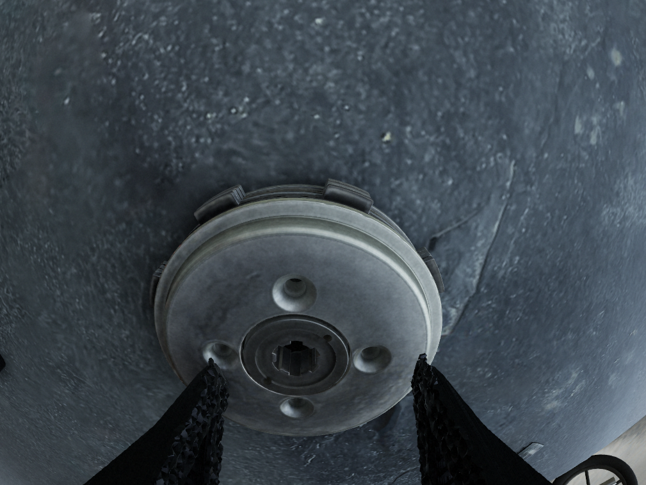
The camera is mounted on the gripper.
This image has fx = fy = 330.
> Compare the depth of the spot at x=324, y=63 and the spot at x=286, y=446. Which is farther? Use a full sentence.
Between the spot at x=324, y=63 and the spot at x=286, y=446, the more distant from the lens is the spot at x=286, y=446.
> How far does the silver pressure plate located at x=201, y=293 lie from the point of view of this shot (metres)? Use a full sentence.
The camera is separated from the silver pressure plate located at x=201, y=293 by 0.101 metres.
> Work out how far the spot at x=427, y=295 is from the camera's viewpoint. (Unit: metres) Use a full sentence.
The range from the camera to the spot at x=427, y=295 is 0.111 metres.
> Compute the depth of the spot at x=407, y=439 in camera coordinates. (Unit: metres) Use a full sentence.
From the viewpoint of this photo, the spot at x=407, y=439 is 0.181 metres away.
